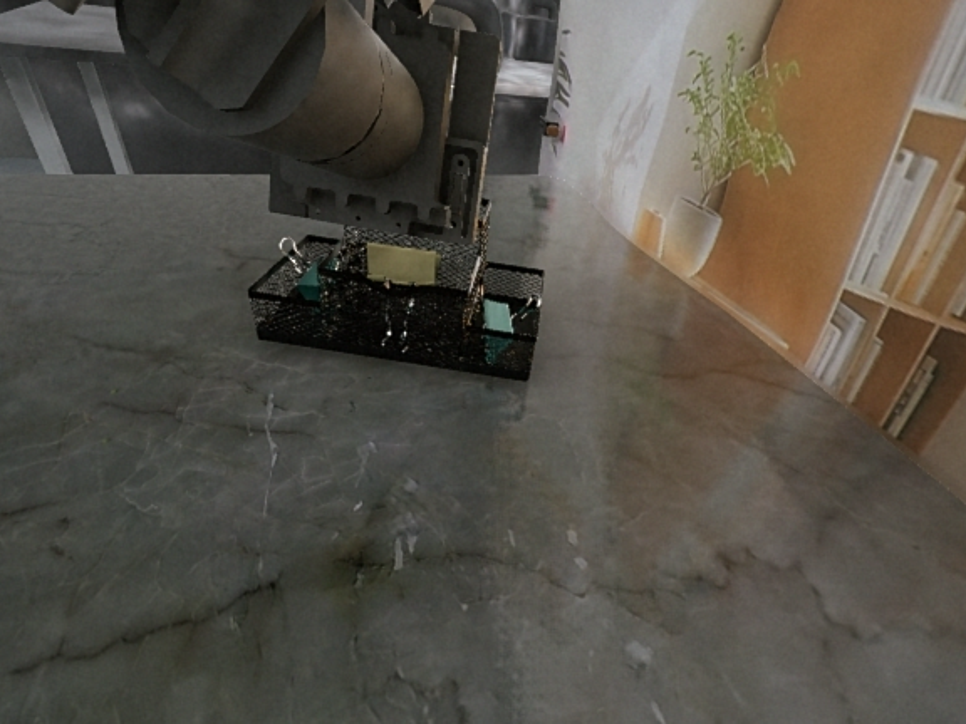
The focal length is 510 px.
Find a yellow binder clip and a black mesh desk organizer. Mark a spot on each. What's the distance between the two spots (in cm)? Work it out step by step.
Yellow binder clip: pixel (386, 257), depth ≈ 36.5 cm
Black mesh desk organizer: pixel (467, 317), depth ≈ 36.6 cm
Difference in the image plane ≈ 7.2 cm
Depth difference = 36.6 - 36.5 = 0.1 cm
Total distance = √(difference in the image plane² + depth difference²) = √(7.2² + 0.1²) = 7.2 cm
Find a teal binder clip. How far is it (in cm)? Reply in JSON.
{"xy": [503, 322], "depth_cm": 38.9}
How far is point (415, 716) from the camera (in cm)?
20.6
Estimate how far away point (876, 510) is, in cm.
32.8
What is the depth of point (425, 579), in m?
0.252
